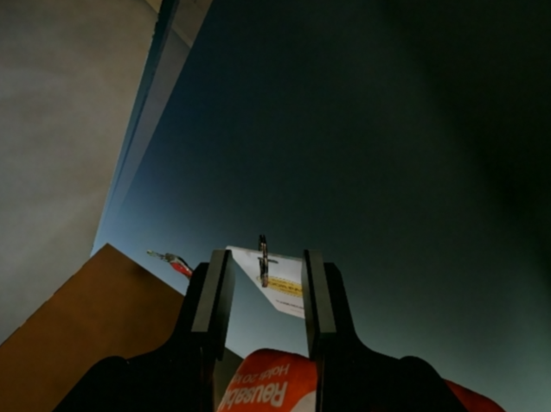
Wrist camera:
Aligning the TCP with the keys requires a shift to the left.
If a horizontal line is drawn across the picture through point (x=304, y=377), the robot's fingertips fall above it.
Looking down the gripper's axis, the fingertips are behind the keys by 67mm.
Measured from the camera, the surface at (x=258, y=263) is 149mm away.
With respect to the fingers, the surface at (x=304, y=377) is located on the right.
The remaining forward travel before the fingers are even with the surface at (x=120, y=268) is 116mm.
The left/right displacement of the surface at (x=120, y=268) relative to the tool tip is 167mm to the left.
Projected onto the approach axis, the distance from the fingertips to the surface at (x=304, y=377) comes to 13mm.
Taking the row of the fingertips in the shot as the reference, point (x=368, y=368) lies below it.
